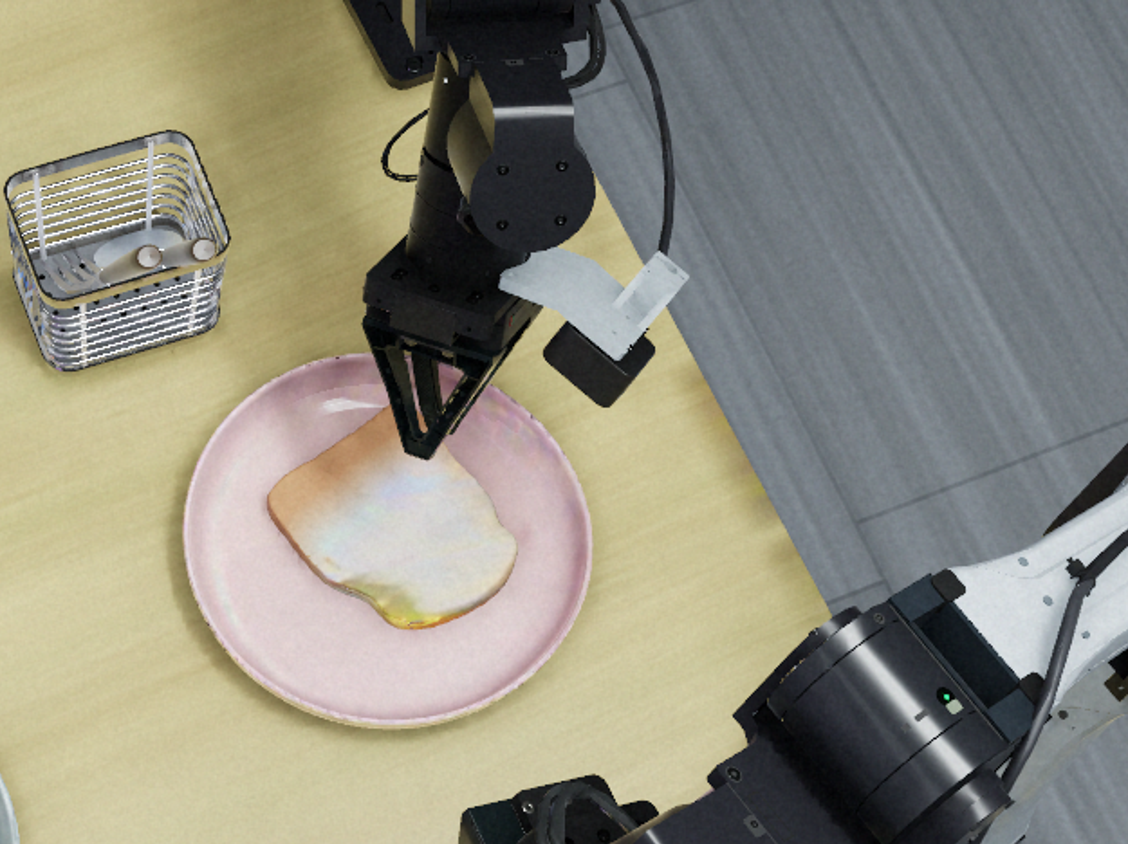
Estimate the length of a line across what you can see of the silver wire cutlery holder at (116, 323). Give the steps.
True size ≈ 11.7 cm
Opposite edges: (90, 149), (150, 354)
Size in pixels = sqrt((150 - 90)^2 + (354 - 149)^2) = 214 px
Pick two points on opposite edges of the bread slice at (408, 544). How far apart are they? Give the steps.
True size ≈ 11.5 cm
Opposite edges: (332, 446), (463, 615)
Size in pixels = sqrt((463 - 332)^2 + (615 - 446)^2) = 214 px
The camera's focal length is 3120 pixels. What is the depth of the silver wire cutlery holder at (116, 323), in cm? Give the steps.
Depth = focal length * true size / size in pixels = 3120 * 11.7 / 214 = 170.6 cm
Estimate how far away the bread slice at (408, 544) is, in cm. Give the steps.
Depth = focal length * true size / size in pixels = 3120 * 11.5 / 214 = 167.7 cm
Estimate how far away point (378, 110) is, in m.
1.75
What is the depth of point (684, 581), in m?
1.66
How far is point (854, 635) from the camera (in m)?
1.06
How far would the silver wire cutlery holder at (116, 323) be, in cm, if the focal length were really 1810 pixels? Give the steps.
Depth = focal length * true size / size in pixels = 1810 * 11.7 / 214 = 99.0 cm
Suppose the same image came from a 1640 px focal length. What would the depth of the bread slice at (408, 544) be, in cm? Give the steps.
Depth = focal length * true size / size in pixels = 1640 * 11.5 / 214 = 88.1 cm
